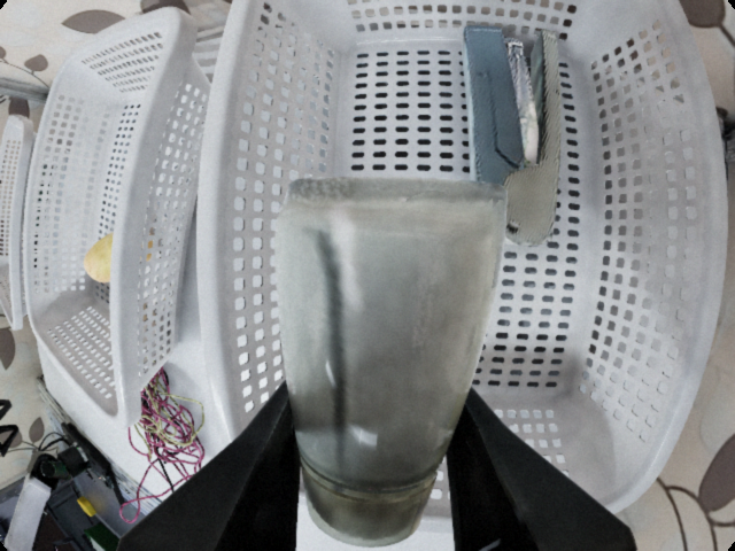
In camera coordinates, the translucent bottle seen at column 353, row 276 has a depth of 6.1 cm.
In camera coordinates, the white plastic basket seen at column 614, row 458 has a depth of 12.6 cm.
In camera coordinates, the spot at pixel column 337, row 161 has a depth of 21.4 cm.
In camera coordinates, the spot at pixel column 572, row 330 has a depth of 19.1 cm.
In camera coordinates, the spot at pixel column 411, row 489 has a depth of 7.4 cm.
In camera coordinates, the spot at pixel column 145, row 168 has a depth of 15.3 cm.
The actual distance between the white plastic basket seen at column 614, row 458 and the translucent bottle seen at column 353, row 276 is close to 20.4 cm.
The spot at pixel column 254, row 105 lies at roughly 14.3 cm from the camera.
